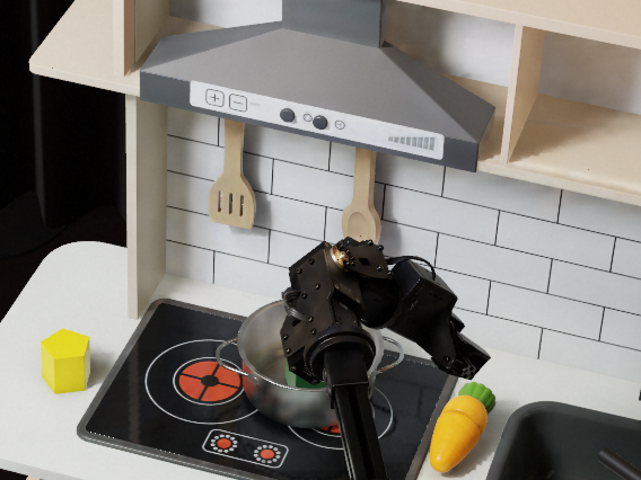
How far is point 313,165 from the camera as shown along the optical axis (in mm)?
1944

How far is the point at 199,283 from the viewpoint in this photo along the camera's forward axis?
6.733 feet

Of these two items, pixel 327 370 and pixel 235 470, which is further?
pixel 235 470

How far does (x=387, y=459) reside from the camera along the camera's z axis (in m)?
1.877

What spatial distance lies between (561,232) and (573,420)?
6.29 inches

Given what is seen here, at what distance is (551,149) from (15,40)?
4.152 ft

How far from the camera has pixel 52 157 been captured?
292.7cm

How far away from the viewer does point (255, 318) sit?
1.933m

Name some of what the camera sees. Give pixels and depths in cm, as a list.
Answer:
- orange carrot [451, 426]: 186.7 cm
- yellow block [75, 367]: 191.4 cm
- wooden slotted spatula [233, 176]: 194.7 cm

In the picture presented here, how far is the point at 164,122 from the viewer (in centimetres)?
195.6

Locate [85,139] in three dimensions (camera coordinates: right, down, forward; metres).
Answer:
(-0.298, -0.128, 2.956)

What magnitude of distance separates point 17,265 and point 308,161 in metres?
1.069

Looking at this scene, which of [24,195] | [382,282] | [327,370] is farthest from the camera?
[24,195]

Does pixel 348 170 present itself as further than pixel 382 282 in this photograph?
Yes

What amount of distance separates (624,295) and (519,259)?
0.092 m

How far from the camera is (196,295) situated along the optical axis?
2038 mm

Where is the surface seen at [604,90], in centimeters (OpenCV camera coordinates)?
(22.2, -11.7, 181.9)

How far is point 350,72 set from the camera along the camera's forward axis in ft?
5.834
